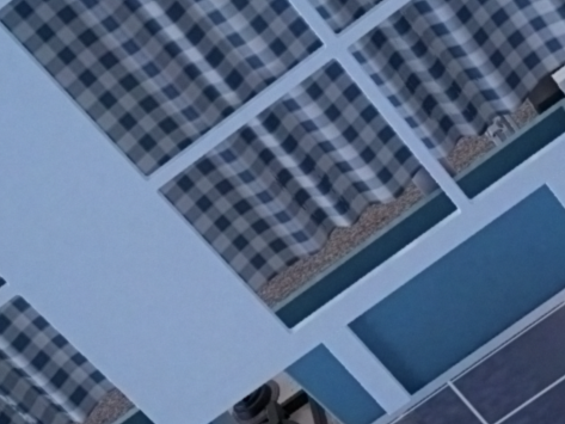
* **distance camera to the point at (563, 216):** 889 mm
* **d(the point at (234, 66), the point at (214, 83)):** 15 mm
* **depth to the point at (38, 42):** 803 mm
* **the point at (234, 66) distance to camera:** 829 mm
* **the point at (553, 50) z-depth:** 855 mm
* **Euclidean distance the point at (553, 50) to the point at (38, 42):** 304 mm
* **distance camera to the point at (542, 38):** 850 mm
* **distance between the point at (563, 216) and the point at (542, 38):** 115 mm
